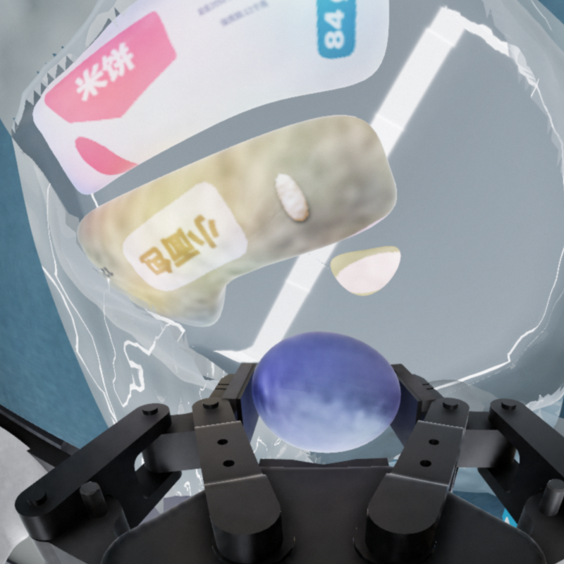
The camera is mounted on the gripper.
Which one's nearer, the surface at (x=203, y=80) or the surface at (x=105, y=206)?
The surface at (x=203, y=80), I think.
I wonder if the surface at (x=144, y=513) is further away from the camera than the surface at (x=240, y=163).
No
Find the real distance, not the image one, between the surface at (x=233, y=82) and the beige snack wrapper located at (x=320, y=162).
It comes to 1.9 inches.
